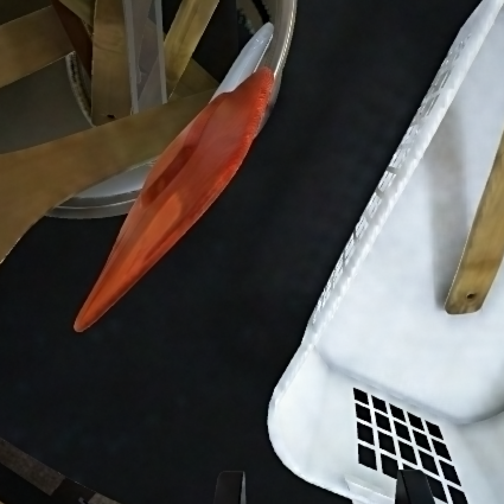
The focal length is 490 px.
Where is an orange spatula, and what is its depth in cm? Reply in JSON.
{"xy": [193, 178], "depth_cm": 9.4}
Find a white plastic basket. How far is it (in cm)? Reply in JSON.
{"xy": [387, 293], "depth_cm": 33.6}
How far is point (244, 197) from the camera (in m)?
0.322
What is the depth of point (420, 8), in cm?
29.0
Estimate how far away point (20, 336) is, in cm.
35.1
